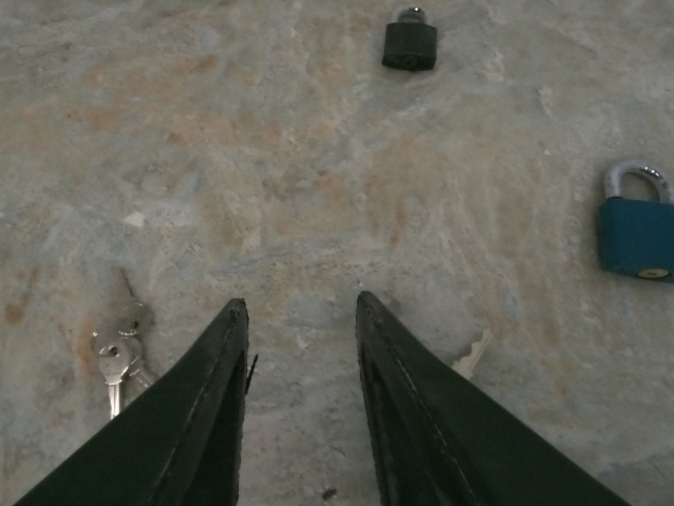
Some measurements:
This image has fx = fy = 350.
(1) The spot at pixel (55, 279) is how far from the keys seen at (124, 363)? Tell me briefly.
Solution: The distance is about 6.3 centimeters.
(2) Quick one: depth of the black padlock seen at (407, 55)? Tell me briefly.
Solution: The camera is 21.5 centimeters from the black padlock seen at (407, 55).
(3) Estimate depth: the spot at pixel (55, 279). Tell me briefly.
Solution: The depth is 17.1 centimeters.
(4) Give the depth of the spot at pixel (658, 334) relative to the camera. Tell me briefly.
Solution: 17.1 centimeters from the camera.
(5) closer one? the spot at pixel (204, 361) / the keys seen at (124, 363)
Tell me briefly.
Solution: The spot at pixel (204, 361), it seems.
